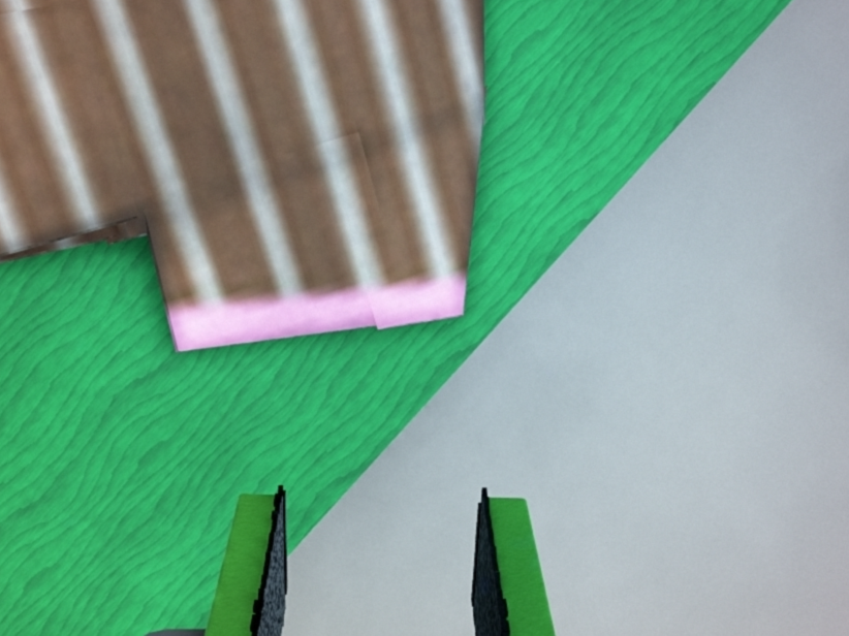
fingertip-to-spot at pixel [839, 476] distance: 16.6 inches.
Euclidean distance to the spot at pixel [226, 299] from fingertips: 7.1 inches.
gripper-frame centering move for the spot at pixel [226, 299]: Left: 2.1 inches, down: 1.1 inches.
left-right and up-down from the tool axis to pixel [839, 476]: Right: 9.2 inches, down: 7.0 inches.
